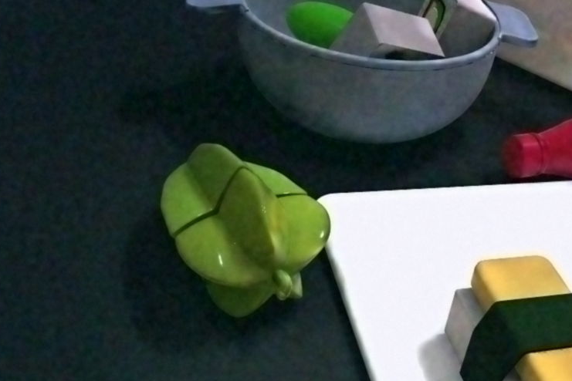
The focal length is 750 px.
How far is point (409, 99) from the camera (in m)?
0.311
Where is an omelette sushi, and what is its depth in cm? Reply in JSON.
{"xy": [523, 333], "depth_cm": 21.7}
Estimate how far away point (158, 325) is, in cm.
25.0
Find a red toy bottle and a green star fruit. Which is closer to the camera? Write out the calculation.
Red toy bottle: at (559, 146), depth: about 33.7 cm
Green star fruit: at (221, 245), depth: about 23.8 cm
Depths: 23.8 < 33.7
Closer to the camera: green star fruit
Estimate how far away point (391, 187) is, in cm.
33.1
